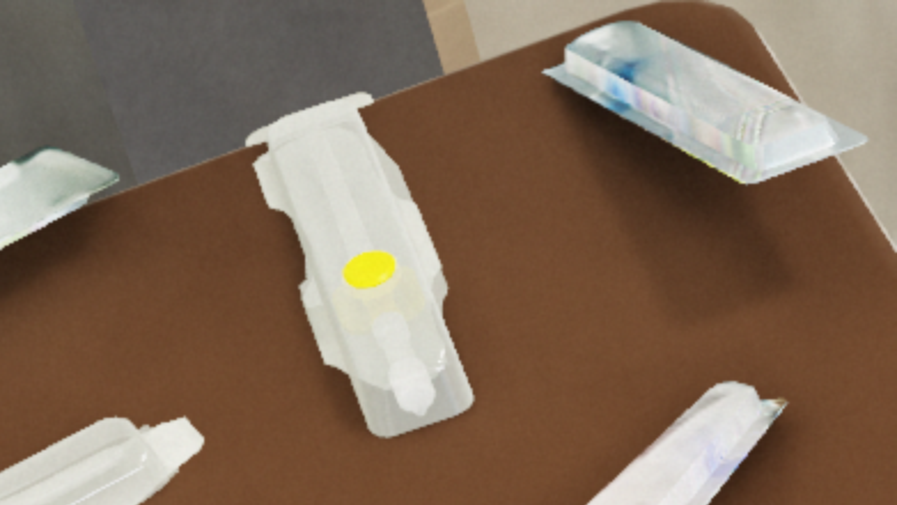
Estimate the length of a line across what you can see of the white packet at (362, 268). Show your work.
Physical size ≈ 3.1 cm
Edges: (300, 291), (432, 243)
Size in pixels = √((432 - 300)² + (291 - 243)²) = 140 px
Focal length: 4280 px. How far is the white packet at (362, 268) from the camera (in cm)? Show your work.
Distance from the camera = focal length × physical size / size in pixels = 4280 × 3.1 / 140 = 94.8 cm
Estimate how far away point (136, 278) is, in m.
0.963
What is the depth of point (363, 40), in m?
1.498
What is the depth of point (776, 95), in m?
0.884
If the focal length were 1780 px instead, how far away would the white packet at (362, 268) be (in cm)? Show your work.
Distance from the camera = focal length × physical size / size in pixels = 1780 × 3.1 / 140 = 39.4 cm
